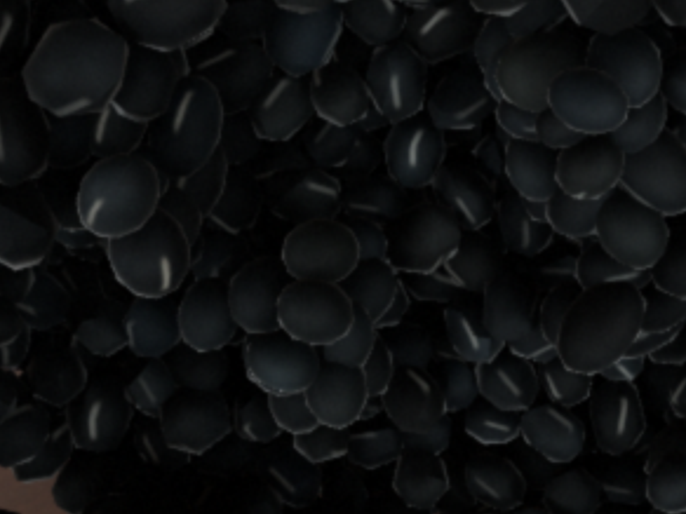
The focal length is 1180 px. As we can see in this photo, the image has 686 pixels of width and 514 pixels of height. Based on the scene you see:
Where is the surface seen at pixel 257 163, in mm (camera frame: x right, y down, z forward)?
(-11, -12, 158)

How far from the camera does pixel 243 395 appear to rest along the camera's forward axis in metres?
0.163

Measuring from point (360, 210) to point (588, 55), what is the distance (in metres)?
0.039

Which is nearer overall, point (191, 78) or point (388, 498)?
point (191, 78)

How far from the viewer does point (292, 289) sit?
139 mm

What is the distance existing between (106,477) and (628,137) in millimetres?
82

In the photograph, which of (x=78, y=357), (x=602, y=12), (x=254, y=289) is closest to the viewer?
(x=602, y=12)

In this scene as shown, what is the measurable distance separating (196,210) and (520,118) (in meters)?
0.040

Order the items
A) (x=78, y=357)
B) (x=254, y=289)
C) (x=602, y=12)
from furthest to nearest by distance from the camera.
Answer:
(x=78, y=357) > (x=254, y=289) > (x=602, y=12)

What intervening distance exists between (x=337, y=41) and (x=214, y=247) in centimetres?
3.1

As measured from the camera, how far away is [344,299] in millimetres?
140

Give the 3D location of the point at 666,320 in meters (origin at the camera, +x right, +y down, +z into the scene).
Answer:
(0.040, 0.008, 0.143)

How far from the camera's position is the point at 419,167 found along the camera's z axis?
154 millimetres

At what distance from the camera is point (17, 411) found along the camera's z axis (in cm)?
15.3

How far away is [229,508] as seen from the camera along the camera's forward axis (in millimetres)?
166

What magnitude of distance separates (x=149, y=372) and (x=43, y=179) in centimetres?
3.2

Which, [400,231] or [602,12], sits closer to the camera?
[602,12]

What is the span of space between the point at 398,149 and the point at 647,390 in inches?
1.95

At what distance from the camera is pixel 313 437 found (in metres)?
0.160

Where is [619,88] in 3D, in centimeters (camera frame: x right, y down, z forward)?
(2.9, -1.8, 12.5)

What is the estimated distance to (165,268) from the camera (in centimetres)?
13.7

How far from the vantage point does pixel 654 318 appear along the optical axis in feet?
0.472
